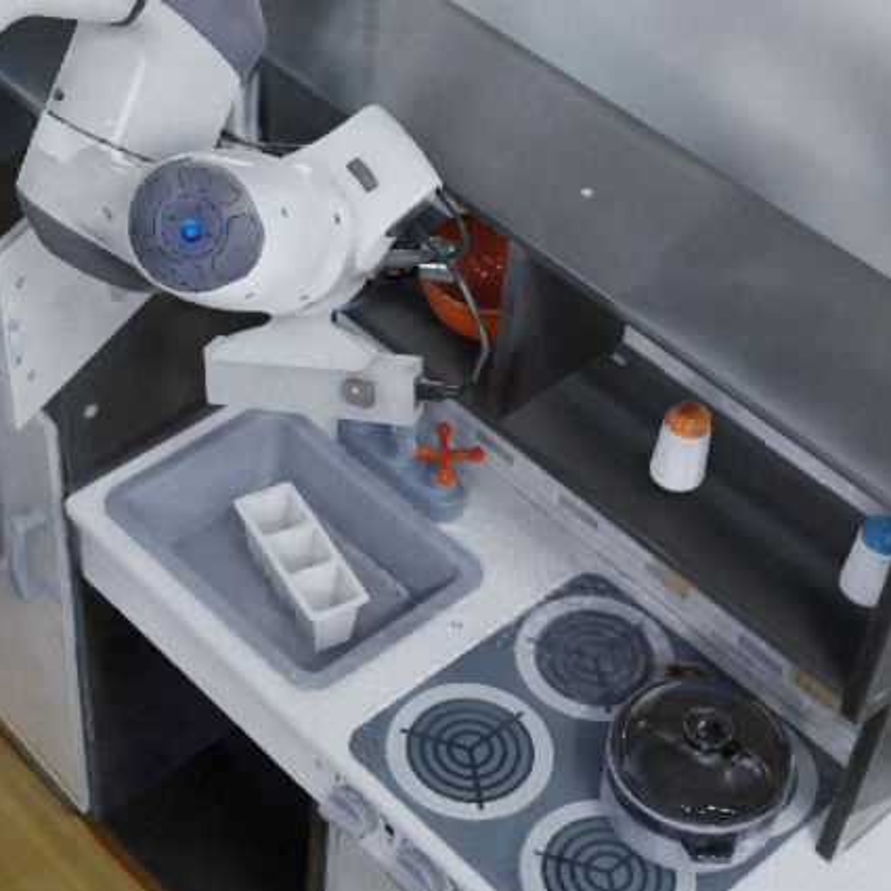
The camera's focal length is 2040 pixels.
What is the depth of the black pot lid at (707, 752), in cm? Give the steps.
Physical size ≈ 12.2 cm
Opposite edges: (610, 752), (794, 752)
Size in pixels = 794 − 610 = 184 px
Distance from the camera = focal length × physical size ÷ size in pixels = 2040 × 12.2 ÷ 184 = 135.3 cm
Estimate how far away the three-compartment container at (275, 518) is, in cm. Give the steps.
Physical size ≈ 13.8 cm
Opposite edges: (256, 492), (349, 637)
Size in pixels = √((349 − 256)² + (637 − 492)²) = 172 px
Distance from the camera = focal length × physical size ÷ size in pixels = 2040 × 13.8 ÷ 172 = 163.7 cm
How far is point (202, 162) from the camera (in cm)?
104.3
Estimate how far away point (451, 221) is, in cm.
141.3
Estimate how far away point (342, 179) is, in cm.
116.6
